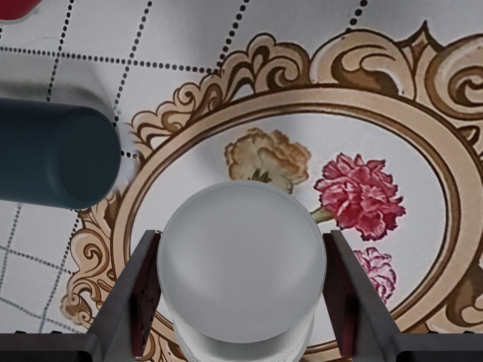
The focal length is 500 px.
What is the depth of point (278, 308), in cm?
15.3
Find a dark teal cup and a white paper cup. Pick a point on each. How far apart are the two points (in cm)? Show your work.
Dark teal cup: pixel (54, 164), depth ≈ 28.8 cm
White paper cup: pixel (209, 257), depth ≈ 15.9 cm
Gap across the image ≈ 10.3 cm
Depth gap = 28.8 − 15.9 = 12.9 cm
Distance = √(gap across the image² + depth gap²) = √(10.3² + 12.9²) = 16.5 cm
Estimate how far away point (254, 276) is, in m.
0.157
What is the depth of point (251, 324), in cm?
15.1
